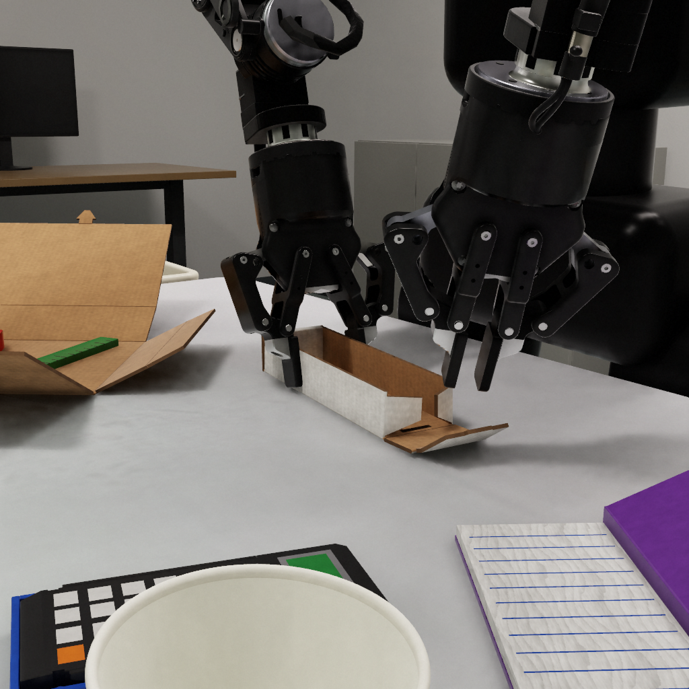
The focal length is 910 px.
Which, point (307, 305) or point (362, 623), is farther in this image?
point (307, 305)

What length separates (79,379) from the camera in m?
0.708

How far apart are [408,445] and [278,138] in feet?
0.880

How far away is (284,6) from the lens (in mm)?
666

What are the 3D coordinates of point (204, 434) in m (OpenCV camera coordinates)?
(-0.091, 0.059, 0.597)

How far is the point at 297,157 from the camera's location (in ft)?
2.181

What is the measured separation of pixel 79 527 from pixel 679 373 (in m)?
0.464

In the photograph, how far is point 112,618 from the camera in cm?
21.3

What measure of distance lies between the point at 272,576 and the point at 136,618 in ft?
0.118

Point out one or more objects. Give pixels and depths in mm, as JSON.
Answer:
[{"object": "ruler", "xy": [77, 353], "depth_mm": 759}, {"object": "cardboard box", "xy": [395, 406], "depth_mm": 579}]

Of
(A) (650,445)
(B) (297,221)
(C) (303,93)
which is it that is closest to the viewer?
(A) (650,445)

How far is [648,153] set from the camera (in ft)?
2.502

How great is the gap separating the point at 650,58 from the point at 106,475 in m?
0.475

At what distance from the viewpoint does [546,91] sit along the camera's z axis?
43.6 cm

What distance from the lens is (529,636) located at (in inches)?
13.77

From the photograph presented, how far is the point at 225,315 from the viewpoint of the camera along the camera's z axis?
95.1cm

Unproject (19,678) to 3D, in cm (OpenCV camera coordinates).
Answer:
(-11.2, 11.5, 31.3)

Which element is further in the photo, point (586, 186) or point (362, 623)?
point (586, 186)
